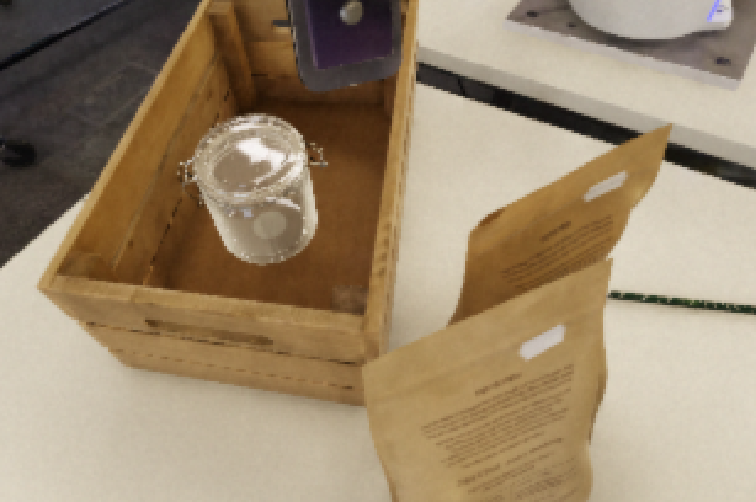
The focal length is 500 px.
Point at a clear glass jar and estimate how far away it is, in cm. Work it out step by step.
Position in the image: (237, 153)
Edges: (209, 132), (312, 235)
Size in pixels = sqrt((312 - 209)^2 + (235 - 132)^2) = 146 px
True size ≈ 13.1 cm
Depth = focal length * true size / size in pixels = 500 * 13.1 / 146 = 44.9 cm
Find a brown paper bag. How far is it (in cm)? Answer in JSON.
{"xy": [518, 402], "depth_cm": 24.3}
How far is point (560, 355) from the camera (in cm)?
24.3
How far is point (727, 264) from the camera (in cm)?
42.0
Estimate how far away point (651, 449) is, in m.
0.344
